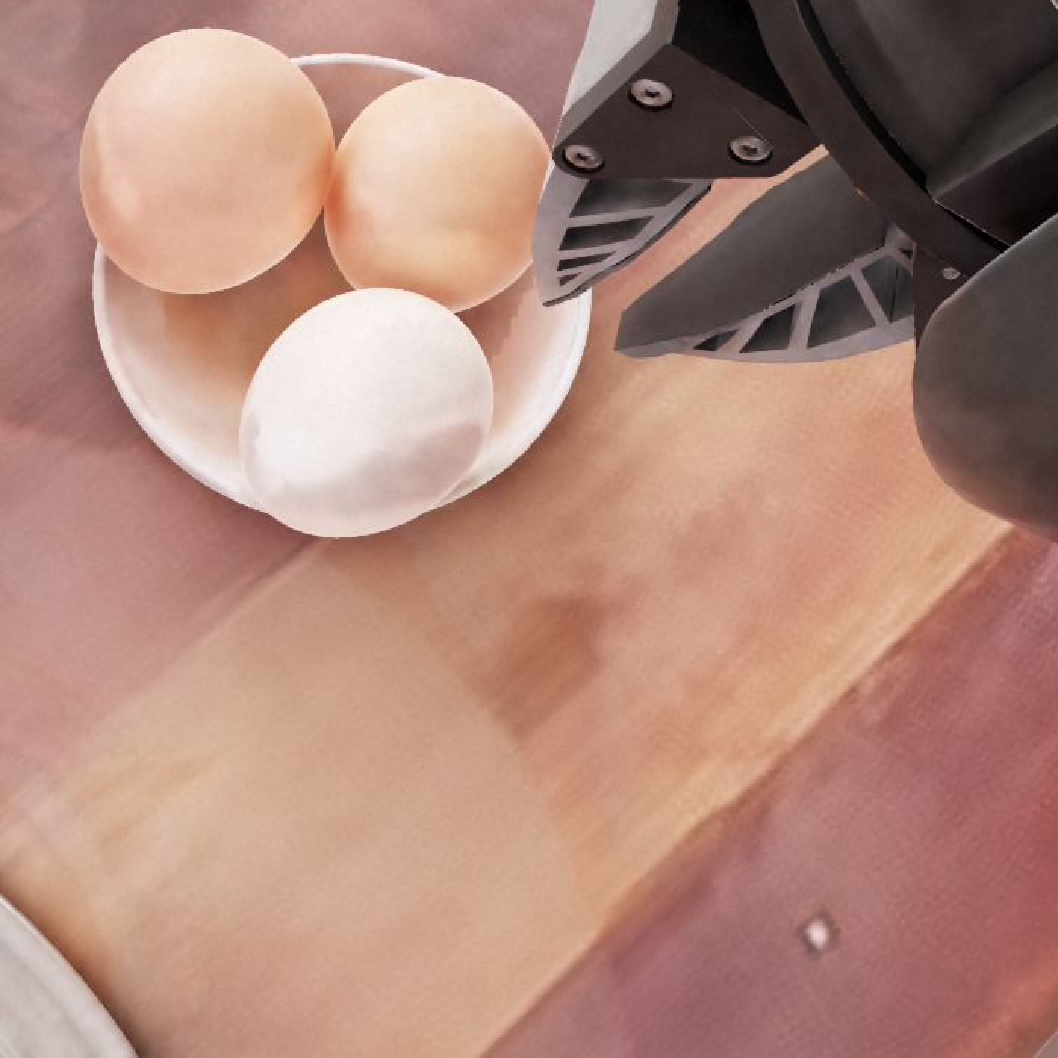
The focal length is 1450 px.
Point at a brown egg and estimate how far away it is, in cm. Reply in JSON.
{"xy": [232, 168], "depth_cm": 27.2}
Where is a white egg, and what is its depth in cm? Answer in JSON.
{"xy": [360, 424], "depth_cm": 27.3}
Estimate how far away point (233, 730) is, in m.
0.326
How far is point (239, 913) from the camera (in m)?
0.320
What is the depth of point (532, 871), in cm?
33.1
